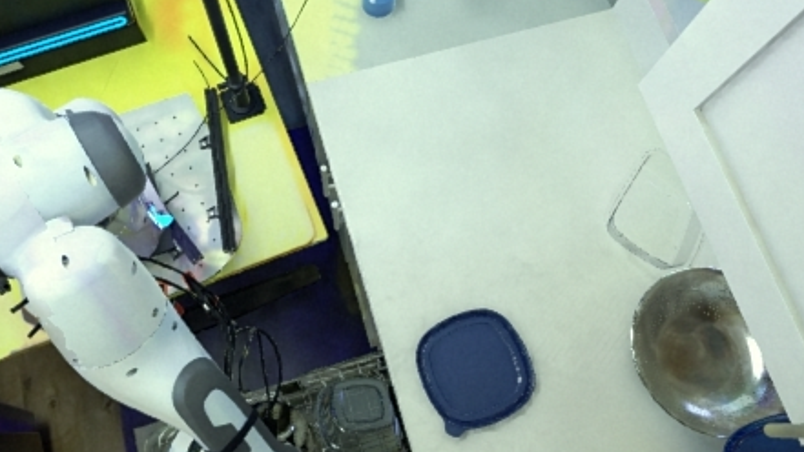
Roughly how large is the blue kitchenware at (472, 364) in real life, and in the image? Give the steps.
Physical span ≈ 18.5 cm
Opposite edges: (449, 317), (500, 420)
Span in the image = √((500 - 449)² + (420 - 317)²) = 115 px
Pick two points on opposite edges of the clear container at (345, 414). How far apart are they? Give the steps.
Physical span ≈ 16.1 cm
Opposite edges: (319, 429), (393, 407)
Span in the image = √((393 - 319)² + (429 - 407)²) = 77 px
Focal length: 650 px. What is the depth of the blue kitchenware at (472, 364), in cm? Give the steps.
Distance = focal length · physical span / span in the image = 650 · 18.5 / 115 = 104.6 cm
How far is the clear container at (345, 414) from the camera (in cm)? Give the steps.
Distance = focal length · physical span / span in the image = 650 · 16.1 / 77 = 135.9 cm
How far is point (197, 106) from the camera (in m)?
1.395
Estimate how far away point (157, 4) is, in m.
1.472
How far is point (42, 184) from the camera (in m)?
0.596
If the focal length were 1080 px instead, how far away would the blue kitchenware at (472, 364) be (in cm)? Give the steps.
Distance = focal length · physical span / span in the image = 1080 · 18.5 / 115 = 173.7 cm
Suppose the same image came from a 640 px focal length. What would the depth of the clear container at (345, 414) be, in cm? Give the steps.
Distance = focal length · physical span / span in the image = 640 · 16.1 / 77 = 133.8 cm
